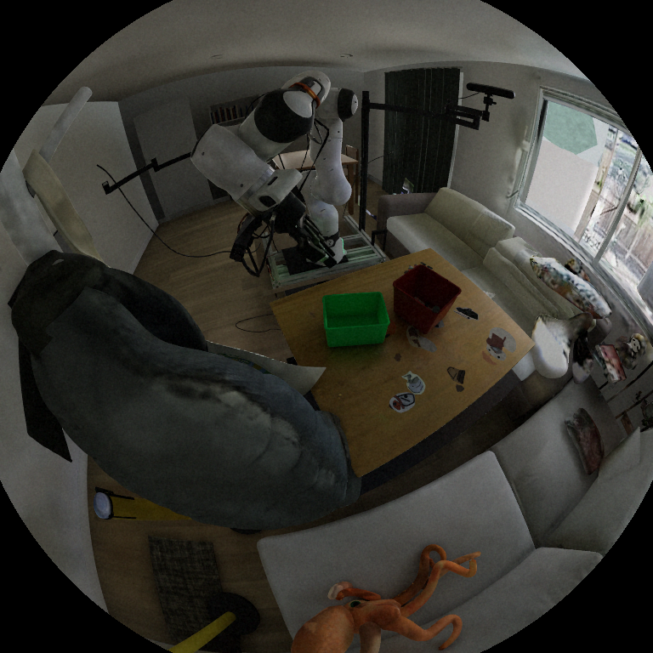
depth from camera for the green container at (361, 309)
Roughly 24 inches
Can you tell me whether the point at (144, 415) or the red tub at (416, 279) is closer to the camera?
The point at (144, 415)
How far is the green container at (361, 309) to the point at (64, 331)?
Roughly 23 inches
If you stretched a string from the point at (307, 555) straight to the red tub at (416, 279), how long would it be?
Roughly 39 inches
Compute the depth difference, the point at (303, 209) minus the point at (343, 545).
Roughly -9 inches
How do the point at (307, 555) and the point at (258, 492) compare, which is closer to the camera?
The point at (258, 492)
